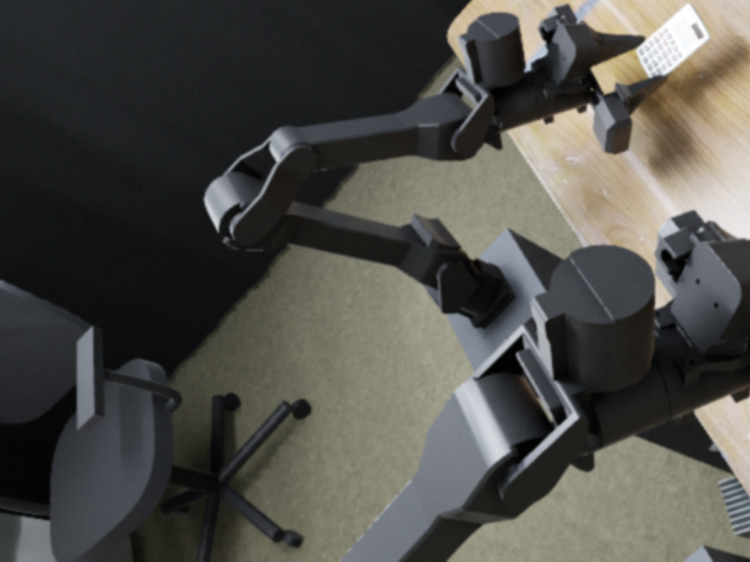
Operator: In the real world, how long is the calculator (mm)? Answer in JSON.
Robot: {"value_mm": 86}
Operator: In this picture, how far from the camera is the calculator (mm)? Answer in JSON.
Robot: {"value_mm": 1116}
